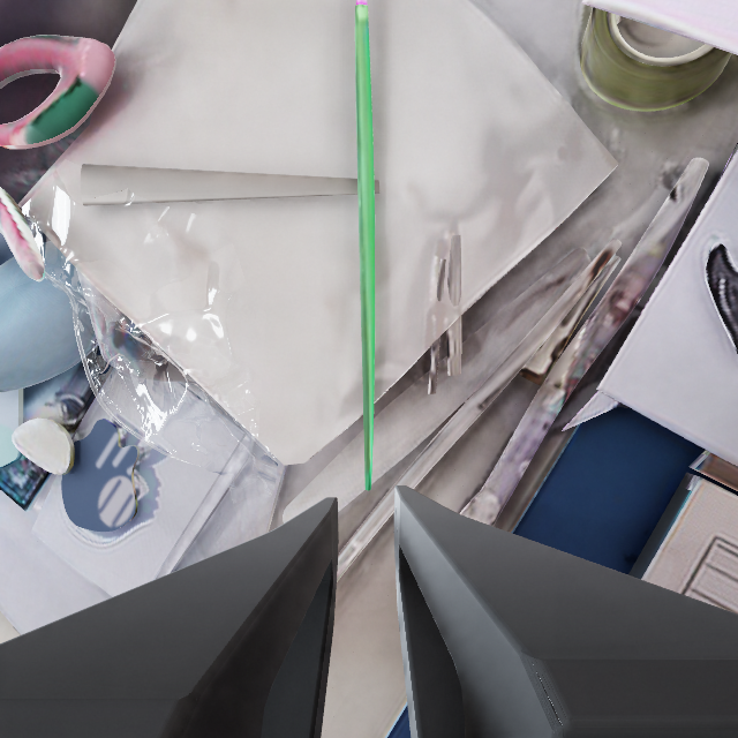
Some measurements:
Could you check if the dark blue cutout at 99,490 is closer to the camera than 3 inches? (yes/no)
no
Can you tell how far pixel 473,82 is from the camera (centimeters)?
about 12.2 centimeters
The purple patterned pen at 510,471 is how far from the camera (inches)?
about 5.2 inches
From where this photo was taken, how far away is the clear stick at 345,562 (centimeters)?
about 14.1 centimeters
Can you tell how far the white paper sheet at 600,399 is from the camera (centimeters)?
about 13.1 centimeters
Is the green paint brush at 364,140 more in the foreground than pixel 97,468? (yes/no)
yes
